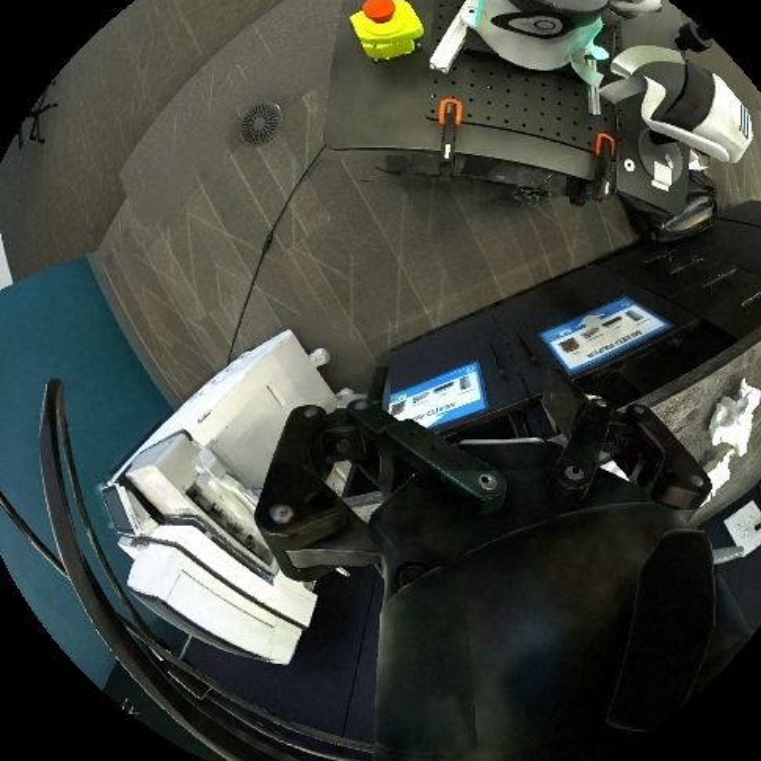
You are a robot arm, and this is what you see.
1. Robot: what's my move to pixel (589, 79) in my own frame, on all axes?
right: 19.4cm; up: 31.4cm; forward: 18.2cm
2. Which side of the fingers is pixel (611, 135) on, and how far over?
right: 26.4cm
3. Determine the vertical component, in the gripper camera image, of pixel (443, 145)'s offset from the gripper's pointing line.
up: 20.0cm
